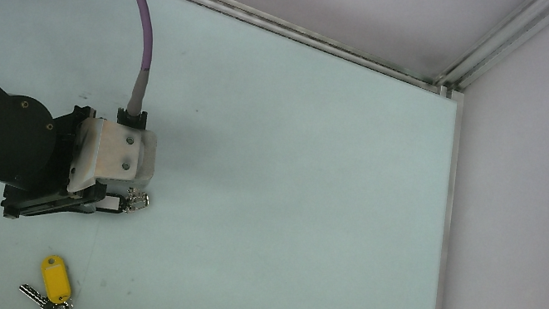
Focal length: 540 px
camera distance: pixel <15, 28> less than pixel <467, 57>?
yes

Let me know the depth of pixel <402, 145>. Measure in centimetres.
70.9 centimeters

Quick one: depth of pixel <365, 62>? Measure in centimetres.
76.3 centimeters

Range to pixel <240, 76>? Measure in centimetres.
67.9 centimeters

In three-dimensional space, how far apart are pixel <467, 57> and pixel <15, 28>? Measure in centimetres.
58.2 centimeters

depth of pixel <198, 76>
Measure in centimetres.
66.3 centimeters

